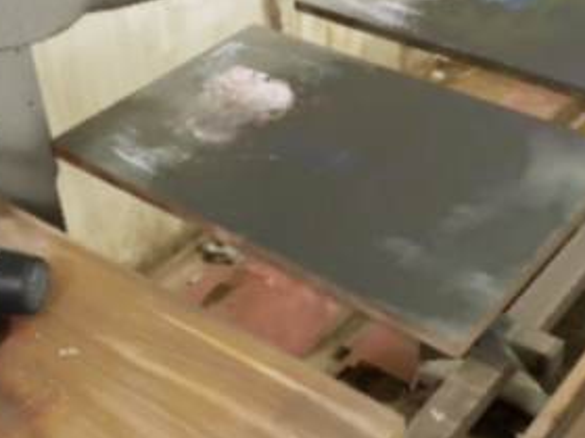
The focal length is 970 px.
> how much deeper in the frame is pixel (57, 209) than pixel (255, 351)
about 0.400 m
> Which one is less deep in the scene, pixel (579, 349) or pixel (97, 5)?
pixel (97, 5)
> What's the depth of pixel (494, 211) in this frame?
about 1.097 m
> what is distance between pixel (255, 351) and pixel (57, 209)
about 0.516 m
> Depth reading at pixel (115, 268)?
about 1.054 m
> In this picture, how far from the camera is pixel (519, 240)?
about 1.055 m
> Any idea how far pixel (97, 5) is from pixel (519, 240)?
about 0.512 m
